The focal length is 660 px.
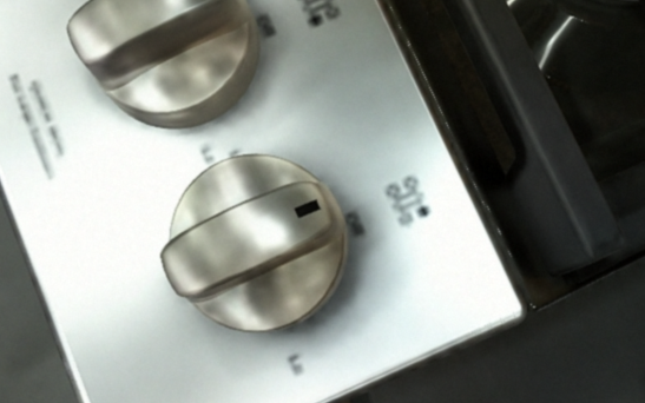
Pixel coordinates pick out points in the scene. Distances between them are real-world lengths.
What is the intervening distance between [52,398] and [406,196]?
3.210 feet

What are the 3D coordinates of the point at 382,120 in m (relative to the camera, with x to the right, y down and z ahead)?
(0.019, -0.025, 0.203)

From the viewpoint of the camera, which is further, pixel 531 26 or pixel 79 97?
pixel 531 26

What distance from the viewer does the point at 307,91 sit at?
0.673 ft

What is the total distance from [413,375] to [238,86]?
0.141 m

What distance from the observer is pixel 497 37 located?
188mm

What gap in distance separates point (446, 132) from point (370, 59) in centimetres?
3.3

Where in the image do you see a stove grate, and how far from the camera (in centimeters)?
[559, 198], 18.2 centimeters

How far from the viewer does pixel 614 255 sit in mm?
197

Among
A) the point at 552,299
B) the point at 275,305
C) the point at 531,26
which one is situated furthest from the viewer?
the point at 531,26

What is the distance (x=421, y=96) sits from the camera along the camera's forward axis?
0.668 feet

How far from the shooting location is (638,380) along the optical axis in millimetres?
287

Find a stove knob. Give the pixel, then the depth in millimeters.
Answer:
(289, 261), 178 millimeters

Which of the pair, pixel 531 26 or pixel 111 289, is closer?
pixel 111 289

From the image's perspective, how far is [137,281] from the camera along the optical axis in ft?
0.658

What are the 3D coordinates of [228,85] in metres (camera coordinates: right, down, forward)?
(-0.027, -0.033, 0.188)

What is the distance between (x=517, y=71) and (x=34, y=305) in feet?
3.332

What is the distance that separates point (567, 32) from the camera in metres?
0.265

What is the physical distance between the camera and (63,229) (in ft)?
0.667
